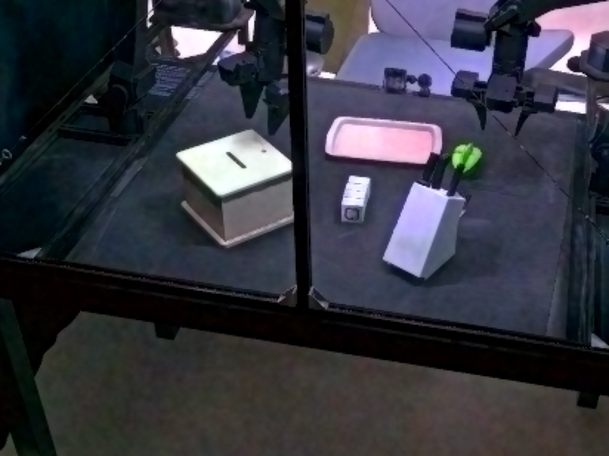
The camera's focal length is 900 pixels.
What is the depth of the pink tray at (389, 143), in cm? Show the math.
Real size ≈ 23.0 cm
Edges: (326, 135), (441, 146)
Apparent size = √((441 − 326)² + (146 − 135)²) = 116 px
Distance from the camera = focal length × real size / apparent size = 900 × 23.0 / 116 = 178.4 cm
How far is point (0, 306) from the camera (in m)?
1.523
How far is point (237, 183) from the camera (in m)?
1.452
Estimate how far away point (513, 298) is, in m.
1.441
